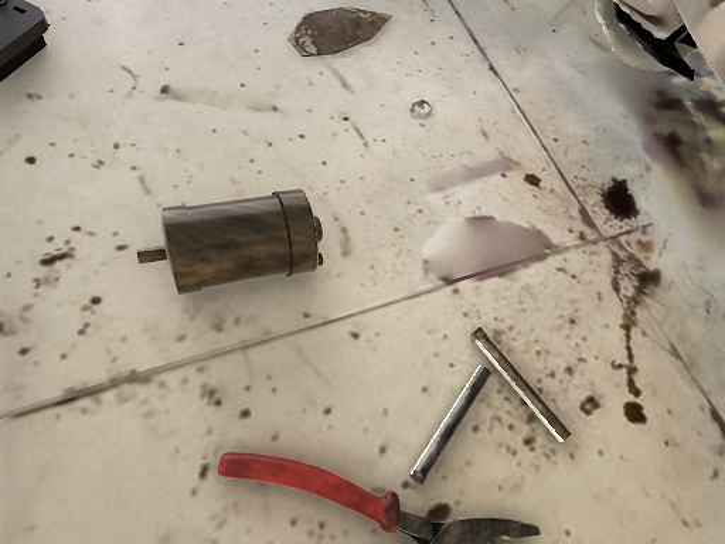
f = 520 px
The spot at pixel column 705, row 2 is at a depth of 13 in.
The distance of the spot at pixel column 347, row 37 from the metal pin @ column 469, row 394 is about 13 in.
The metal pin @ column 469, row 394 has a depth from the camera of 12 in.
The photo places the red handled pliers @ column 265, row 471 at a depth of 11 in.
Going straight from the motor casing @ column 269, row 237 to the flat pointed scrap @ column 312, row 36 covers 9 in.
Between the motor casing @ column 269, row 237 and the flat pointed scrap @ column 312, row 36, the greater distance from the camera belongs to the flat pointed scrap.
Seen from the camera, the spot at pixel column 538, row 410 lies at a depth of 13 in.
